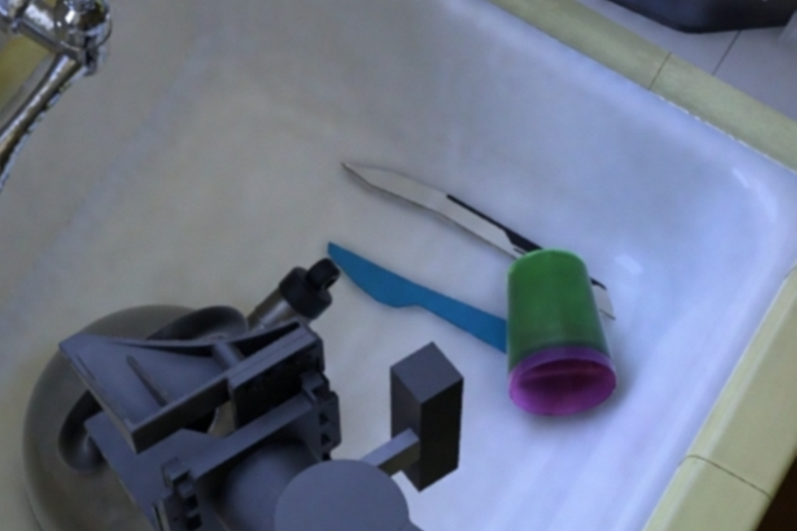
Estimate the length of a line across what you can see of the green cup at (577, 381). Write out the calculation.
Physical span ≈ 7.7 cm
Opposite edges: (508, 381), (617, 381)
Span in pixels = 617 - 508 = 109 px
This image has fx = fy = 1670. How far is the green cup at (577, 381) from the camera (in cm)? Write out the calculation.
Distance from the camera = focal length × physical span / span in pixels = 1670 × 7.7 / 109 = 118.0 cm
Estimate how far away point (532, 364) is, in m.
1.142
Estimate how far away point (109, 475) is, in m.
1.054
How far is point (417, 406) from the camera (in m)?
0.790
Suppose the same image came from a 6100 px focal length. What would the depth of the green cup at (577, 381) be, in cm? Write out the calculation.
Distance from the camera = focal length × physical span / span in pixels = 6100 × 7.7 / 109 = 430.9 cm
